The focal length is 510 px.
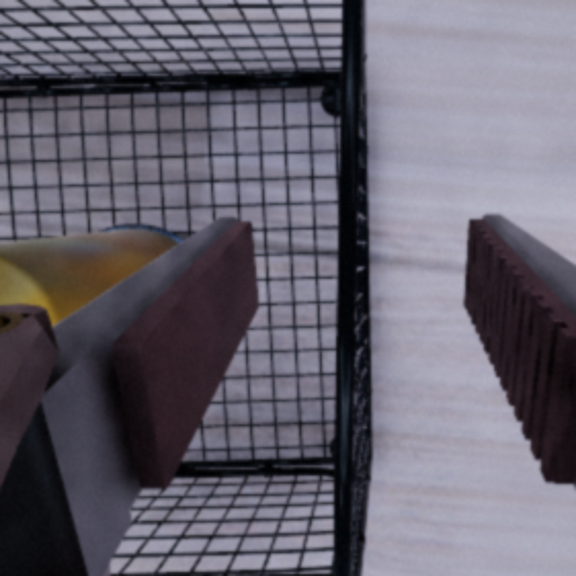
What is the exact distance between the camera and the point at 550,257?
0.072m

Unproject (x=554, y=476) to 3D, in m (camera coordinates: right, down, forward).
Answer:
(0.032, 0.022, 0.056)

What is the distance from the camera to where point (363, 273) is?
0.251m

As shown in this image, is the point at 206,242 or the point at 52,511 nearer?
the point at 52,511

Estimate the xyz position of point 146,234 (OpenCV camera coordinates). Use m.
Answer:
(-0.065, -0.026, 0.260)

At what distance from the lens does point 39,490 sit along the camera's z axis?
4.8 centimetres

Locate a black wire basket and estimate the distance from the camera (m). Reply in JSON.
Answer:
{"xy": [353, 275], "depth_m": 0.105}

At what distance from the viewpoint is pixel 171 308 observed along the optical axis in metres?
0.066

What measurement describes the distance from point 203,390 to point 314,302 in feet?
0.625

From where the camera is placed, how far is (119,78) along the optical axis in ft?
0.902

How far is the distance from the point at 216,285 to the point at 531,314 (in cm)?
4.7

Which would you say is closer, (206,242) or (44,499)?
(44,499)

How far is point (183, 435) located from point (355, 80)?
0.243ft

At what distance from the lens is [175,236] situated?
0.272m

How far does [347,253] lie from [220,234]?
0.025m

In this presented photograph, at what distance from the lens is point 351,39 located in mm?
102

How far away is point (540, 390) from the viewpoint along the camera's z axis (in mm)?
59
